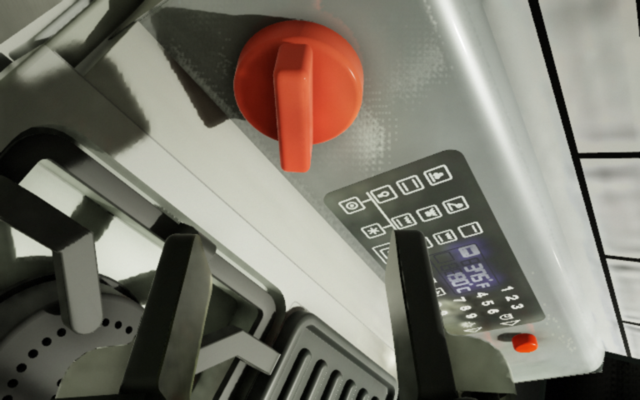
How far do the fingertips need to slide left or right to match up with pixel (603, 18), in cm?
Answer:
That's 8.9 cm right.
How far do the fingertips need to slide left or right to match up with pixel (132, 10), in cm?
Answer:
That's 5.5 cm left.
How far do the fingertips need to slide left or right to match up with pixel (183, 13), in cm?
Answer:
That's 3.5 cm left.
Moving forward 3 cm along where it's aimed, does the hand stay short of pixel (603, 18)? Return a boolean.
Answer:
True
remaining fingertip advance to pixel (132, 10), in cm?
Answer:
It's 7.8 cm.
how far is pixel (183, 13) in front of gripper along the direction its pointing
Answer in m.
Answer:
0.066 m in the pointing direction.
